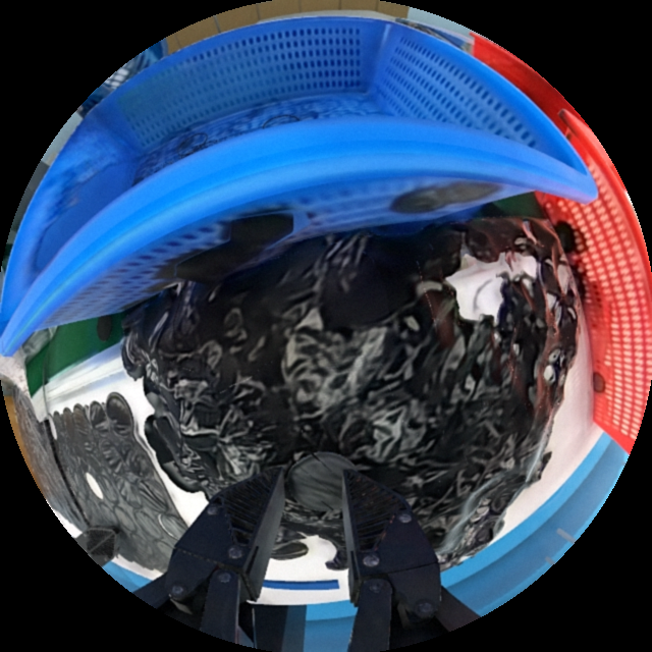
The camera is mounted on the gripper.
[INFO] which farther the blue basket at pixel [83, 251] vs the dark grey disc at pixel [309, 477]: the dark grey disc
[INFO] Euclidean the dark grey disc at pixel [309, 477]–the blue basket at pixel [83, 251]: 0.13m
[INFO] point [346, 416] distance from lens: 0.12m
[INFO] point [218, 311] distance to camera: 0.13m
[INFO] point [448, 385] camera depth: 0.12m
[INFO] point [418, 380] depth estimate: 0.12m
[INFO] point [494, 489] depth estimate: 0.12m
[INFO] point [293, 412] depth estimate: 0.12m
